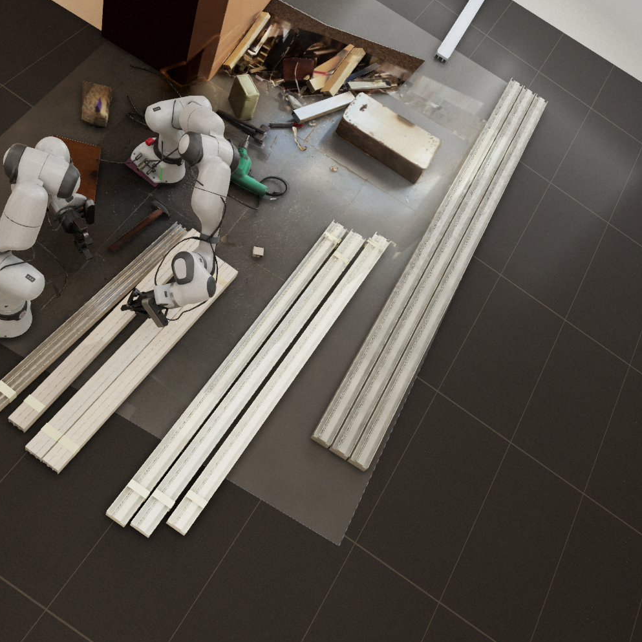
Please tell me the depth of the long profiles @ (401, 364) as seen from the camera. I need it in m. Number only. 2.90
The spot at pixel (185, 27) vs the white square tube @ (333, 103), which is nearer the lens? spot at pixel (185, 27)
Depth of the rectangular block @ (407, 147) from the viewer (m)? Number only. 3.35
Is the distance from the camera to the spot at pixel (305, 41) smaller than the distance from the camera to the spot at pixel (94, 357)? Yes or no? no
Depth reading at the spot at pixel (35, 608) (m)? Number only. 2.16
